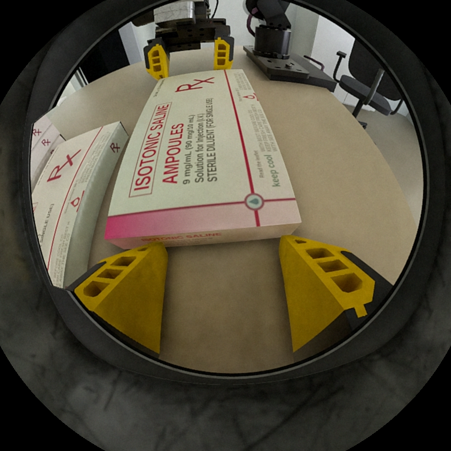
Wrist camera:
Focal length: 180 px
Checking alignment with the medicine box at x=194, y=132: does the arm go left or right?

Going by the photo, left.

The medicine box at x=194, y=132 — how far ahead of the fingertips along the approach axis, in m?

That'd be 0.061 m.

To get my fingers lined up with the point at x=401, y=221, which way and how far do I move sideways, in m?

Roughly 0.172 m to the right for the point at x=401, y=221.

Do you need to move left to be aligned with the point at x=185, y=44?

yes

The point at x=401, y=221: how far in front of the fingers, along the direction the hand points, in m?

Looks like 0.017 m.

